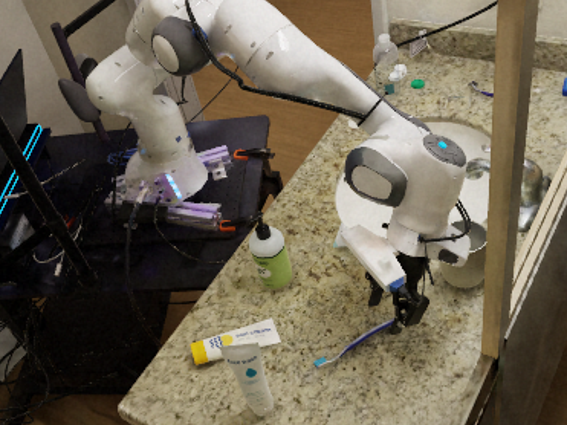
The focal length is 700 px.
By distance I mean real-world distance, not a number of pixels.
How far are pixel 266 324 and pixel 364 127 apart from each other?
0.41 m

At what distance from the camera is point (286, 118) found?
10.202 ft

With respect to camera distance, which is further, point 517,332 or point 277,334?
point 277,334

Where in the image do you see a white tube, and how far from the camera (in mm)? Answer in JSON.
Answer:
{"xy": [255, 335], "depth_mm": 1281}

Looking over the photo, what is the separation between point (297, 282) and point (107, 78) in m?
0.56

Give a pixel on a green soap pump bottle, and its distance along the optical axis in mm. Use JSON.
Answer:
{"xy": [272, 266], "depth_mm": 1311}

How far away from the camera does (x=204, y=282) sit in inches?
61.67

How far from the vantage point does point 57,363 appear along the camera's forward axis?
2185 millimetres

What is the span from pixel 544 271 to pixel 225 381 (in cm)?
59.8

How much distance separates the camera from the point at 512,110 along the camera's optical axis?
0.76 meters

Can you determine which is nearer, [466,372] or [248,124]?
[466,372]

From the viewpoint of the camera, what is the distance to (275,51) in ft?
3.55

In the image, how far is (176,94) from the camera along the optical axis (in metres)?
2.58

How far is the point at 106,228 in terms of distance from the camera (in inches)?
68.06

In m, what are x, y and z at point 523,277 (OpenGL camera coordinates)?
(0.381, -0.104, -1.135)

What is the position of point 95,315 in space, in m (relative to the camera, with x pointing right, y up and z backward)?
(-0.628, -0.344, -2.297)

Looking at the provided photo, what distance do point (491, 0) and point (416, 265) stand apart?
838mm

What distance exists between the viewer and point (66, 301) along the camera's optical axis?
93.01 inches

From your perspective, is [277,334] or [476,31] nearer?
[277,334]
